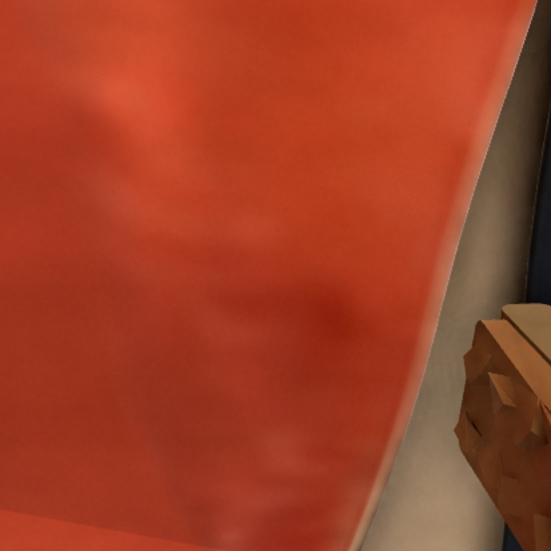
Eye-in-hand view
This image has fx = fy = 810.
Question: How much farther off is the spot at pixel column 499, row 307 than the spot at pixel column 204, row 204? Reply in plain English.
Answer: The spot at pixel column 499, row 307 is farther by 3.4 centimeters.

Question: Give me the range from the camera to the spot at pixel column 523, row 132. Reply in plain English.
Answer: About 7.7 centimeters from the camera.

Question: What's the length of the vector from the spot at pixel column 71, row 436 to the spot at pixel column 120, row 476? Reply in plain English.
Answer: Around 0.6 centimeters, point to point.

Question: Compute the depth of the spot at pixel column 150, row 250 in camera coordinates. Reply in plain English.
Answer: Depth: 5.1 centimeters.

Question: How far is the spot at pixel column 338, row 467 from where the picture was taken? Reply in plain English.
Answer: It's about 6.5 centimeters away.

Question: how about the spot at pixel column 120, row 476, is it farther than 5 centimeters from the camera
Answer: Yes

